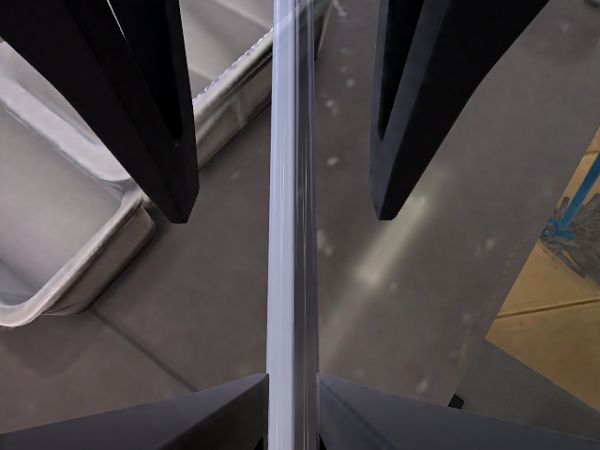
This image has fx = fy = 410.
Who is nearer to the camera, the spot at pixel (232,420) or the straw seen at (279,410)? Looking at the spot at pixel (232,420) and the straw seen at (279,410), the camera sits closer to the spot at pixel (232,420).
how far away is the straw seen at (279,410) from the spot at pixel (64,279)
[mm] Taking depth into account, the spot at pixel (64,279) and the straw seen at (279,410) are 135 millimetres apart.
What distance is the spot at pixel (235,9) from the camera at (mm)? The z-distance from the camera to the spot at pixel (235,9) is 255 millimetres.
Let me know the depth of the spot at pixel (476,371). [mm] The spot at pixel (476,371) is at a depth of 789 millimetres.
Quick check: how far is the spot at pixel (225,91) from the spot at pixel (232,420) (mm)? The straight-line distance between the spot at pixel (225,91) and the spot at pixel (232,420) is 177 millimetres.
